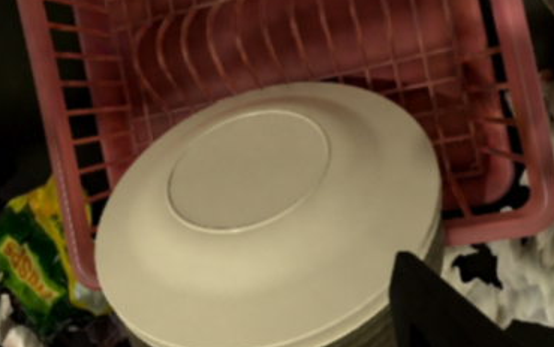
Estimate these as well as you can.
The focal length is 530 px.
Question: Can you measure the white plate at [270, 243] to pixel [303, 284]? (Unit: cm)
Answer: 3.0 cm

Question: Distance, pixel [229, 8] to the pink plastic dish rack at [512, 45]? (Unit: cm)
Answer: 25.2 cm

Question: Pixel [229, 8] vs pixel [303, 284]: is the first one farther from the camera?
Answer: yes

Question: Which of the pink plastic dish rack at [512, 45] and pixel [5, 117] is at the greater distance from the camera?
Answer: pixel [5, 117]

